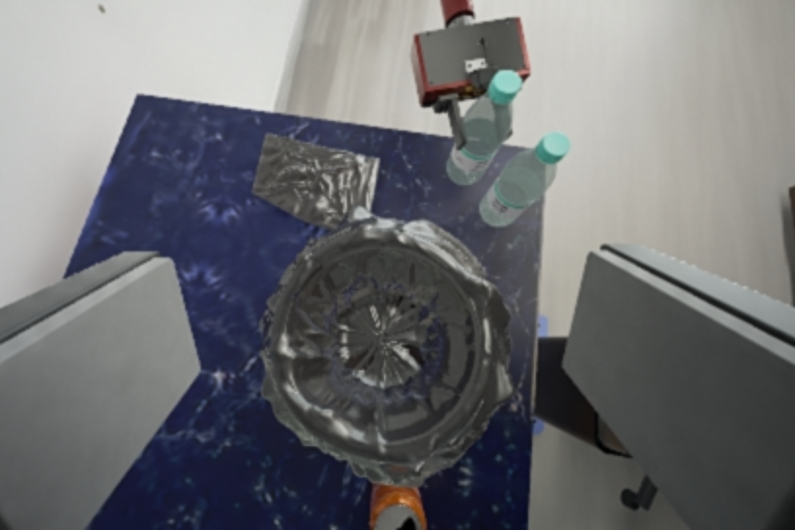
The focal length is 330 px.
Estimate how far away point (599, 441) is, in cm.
46.8
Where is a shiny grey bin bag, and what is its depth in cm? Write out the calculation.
Position in the image: (454, 390)
Edges: (287, 266), (487, 428)
Apparent span = √((487 - 287)² + (428 - 266)²) = 257 px
True span ≈ 22.3 cm
Distance from the camera = focal length · true span / apparent span = 330 · 22.3 / 257 = 28.6 cm
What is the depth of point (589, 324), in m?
0.061
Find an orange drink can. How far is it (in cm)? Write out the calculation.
Position in the image: (394, 517)
Edges: (370, 522), (424, 522)
Apparent span = 424 - 370 = 54 px
True span ≈ 6.2 cm
Distance from the camera = focal length · true span / apparent span = 330 · 6.2 / 54 = 37.9 cm
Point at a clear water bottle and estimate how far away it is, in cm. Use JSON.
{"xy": [488, 125], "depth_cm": 41.3}
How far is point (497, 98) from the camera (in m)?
0.379
